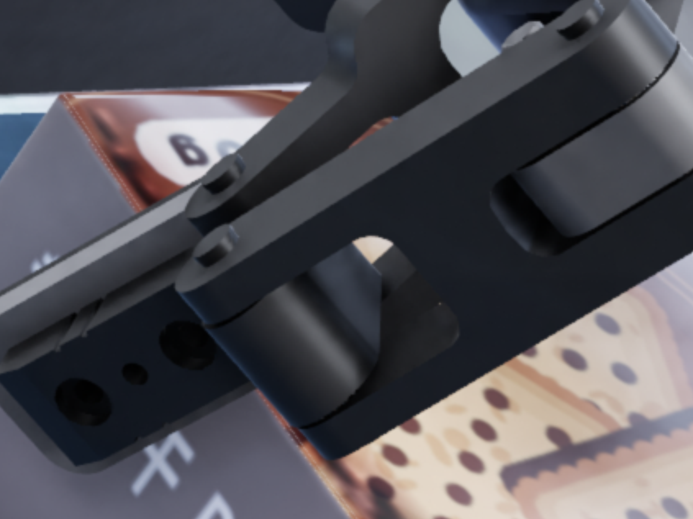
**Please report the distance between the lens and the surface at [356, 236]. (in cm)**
It's 50.3 cm away.

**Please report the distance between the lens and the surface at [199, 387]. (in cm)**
It's 54.2 cm away.

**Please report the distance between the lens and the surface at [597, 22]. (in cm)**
It's 49.1 cm away.

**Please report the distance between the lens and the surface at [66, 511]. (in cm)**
It's 58.0 cm away.

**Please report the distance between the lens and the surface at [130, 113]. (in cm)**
It's 58.5 cm away.

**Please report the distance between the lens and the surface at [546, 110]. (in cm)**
It's 49.2 cm away.

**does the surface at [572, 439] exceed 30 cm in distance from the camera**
Yes

